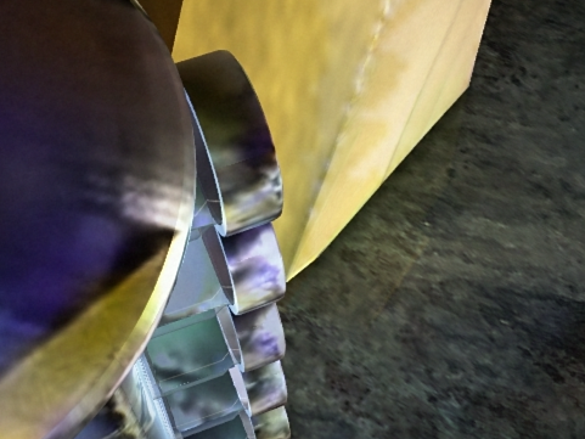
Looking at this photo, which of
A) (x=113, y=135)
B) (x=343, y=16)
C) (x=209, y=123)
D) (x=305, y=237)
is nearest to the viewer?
(x=113, y=135)

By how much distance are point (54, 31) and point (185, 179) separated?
1.93 inches

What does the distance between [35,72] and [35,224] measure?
0.038 metres

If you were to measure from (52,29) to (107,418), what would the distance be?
105 millimetres

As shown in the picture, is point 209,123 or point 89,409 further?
point 209,123

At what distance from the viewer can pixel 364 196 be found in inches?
22.53

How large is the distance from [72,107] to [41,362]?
5.8 cm

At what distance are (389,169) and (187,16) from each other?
0.154 m

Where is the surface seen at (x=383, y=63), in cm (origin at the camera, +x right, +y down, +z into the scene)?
(4.1, -7.0, 46.0)

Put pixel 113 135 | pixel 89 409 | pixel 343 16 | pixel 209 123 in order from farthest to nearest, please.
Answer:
1. pixel 343 16
2. pixel 209 123
3. pixel 113 135
4. pixel 89 409

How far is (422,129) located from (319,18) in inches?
6.41

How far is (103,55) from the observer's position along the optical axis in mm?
227

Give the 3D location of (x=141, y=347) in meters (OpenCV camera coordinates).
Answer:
(-0.030, 0.025, 0.201)

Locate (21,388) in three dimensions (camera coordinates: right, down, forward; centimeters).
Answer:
(-5.1, 3.2, 19.2)

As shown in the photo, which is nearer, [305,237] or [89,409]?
[89,409]

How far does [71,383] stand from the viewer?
0.193 meters

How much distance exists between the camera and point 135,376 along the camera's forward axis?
0.283 meters

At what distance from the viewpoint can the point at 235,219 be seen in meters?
0.253

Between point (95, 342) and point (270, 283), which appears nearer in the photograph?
point (95, 342)

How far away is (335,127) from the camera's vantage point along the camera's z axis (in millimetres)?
468

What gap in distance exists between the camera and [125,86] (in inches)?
8.80

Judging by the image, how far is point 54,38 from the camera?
229mm

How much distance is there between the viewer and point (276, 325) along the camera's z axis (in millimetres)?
345
